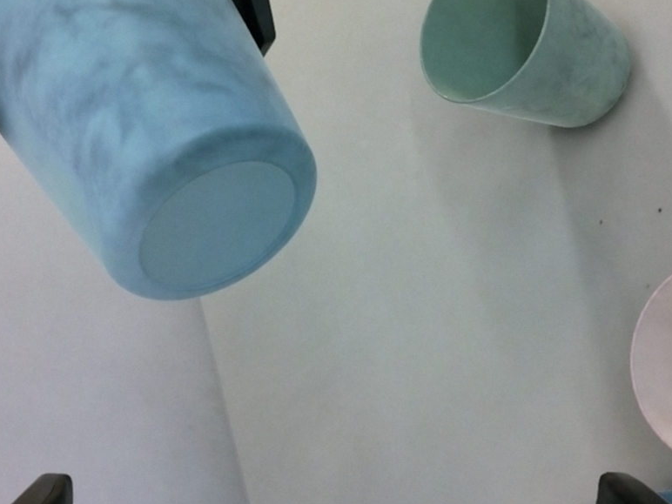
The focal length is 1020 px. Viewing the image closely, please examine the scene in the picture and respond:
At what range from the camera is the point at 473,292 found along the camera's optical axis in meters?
0.556

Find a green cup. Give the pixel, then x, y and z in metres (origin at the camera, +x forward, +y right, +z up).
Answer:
(487, 23), at (0.517, 0.076, 0.115)

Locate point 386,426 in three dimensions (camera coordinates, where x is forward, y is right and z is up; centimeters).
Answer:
(58.7, 2.9, -10.0)

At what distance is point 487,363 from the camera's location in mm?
540

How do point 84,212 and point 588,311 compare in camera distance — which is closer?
point 84,212

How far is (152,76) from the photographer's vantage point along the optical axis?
0.229 m

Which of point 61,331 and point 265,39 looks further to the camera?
point 61,331

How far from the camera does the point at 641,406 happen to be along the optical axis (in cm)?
37.8

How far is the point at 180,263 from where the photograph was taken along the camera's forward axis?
9.66 inches

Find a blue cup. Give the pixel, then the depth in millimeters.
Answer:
(141, 155), 222 millimeters

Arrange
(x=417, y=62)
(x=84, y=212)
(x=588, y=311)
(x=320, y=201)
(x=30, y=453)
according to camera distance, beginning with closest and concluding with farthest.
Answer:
(x=84, y=212), (x=588, y=311), (x=30, y=453), (x=417, y=62), (x=320, y=201)

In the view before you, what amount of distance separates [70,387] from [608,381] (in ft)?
1.067

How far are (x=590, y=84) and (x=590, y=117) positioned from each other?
0.093ft

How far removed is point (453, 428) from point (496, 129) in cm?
16.5

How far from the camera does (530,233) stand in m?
0.535

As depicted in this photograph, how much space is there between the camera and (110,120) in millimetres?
227

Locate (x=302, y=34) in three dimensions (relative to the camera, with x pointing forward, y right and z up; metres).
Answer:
(0.710, -0.023, 0.151)

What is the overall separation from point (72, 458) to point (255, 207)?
0.401 m

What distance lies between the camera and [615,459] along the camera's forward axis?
47.6 cm
